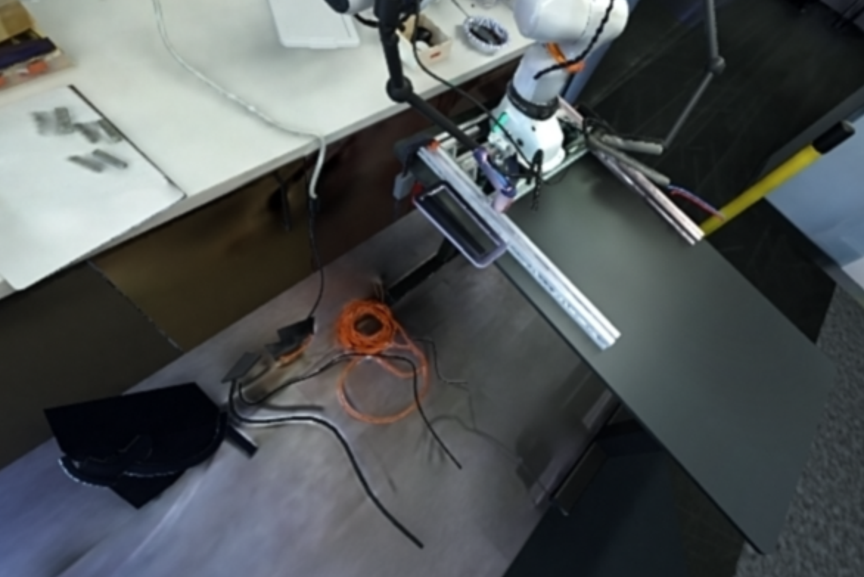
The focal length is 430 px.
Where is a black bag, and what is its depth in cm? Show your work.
Location: (170, 443)
Opposite edges: (62, 464), (239, 432)
Span in pixels = sqrt((239 - 62)**2 + (464 - 432)**2) = 180 px
True span ~ 48.8 cm
Distance = focal length * true span / span in pixels = 430 * 48.8 / 180 = 116.6 cm
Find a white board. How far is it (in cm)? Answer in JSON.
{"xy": [27, 192], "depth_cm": 72.2}
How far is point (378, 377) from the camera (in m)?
1.584
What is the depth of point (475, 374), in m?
1.707
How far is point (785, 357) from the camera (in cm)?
111.4
